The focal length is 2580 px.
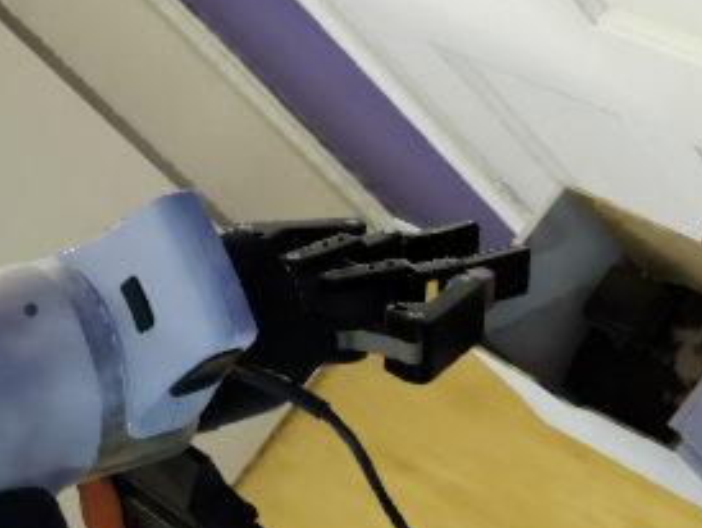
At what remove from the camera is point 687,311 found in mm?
1146

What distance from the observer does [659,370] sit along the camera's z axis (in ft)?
3.73

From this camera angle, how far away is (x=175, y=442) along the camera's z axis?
1.00 meters

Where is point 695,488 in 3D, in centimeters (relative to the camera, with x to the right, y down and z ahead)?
(14.4, 9.4, 107.8)

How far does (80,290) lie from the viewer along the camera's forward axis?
0.97 m

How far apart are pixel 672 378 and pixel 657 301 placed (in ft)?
0.12

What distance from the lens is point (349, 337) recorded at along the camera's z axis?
40.85 inches

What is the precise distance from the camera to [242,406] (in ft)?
3.36

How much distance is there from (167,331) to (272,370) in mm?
78

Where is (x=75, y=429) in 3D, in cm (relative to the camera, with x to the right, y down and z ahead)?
(-10.2, 6.1, 96.3)

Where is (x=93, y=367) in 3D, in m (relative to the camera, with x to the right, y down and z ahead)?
(-0.095, 0.038, 0.962)

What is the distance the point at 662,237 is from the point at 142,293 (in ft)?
0.85

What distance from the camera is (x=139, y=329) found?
3.149 ft

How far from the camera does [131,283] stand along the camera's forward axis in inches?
37.82

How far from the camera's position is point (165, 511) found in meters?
1.04

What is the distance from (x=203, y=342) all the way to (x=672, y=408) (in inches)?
10.47
